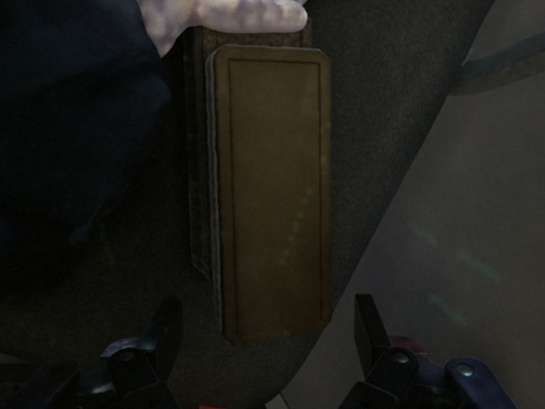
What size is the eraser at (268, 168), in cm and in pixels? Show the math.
Physical size ≈ 12.6 cm
Opposite edges: (268, 46), (268, 340)
Size in the image = 340 - 46 = 294 px
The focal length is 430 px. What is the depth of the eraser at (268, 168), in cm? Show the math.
Distance = focal length * physical size / size in the image = 430 * 12.6 / 294 = 18.4 cm
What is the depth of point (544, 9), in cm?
43.8
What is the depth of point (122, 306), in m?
0.229
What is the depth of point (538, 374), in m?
0.413
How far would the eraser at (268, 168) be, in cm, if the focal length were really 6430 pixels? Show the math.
Distance = focal length * physical size / size in the image = 6430 * 12.6 / 294 = 275.6 cm
